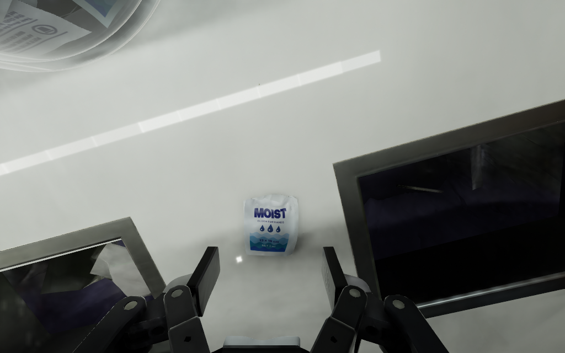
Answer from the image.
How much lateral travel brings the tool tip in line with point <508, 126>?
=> 18.4 centimetres to the right
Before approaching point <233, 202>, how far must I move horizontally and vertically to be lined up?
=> 3.4 centimetres to the left and 2.2 centimetres up
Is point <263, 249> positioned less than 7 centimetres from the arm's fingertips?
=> Yes
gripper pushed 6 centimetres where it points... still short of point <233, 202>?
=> No
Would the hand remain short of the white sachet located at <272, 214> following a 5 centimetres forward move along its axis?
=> No
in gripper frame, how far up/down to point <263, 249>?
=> 2.1 centimetres down
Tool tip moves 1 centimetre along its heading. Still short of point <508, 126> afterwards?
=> Yes
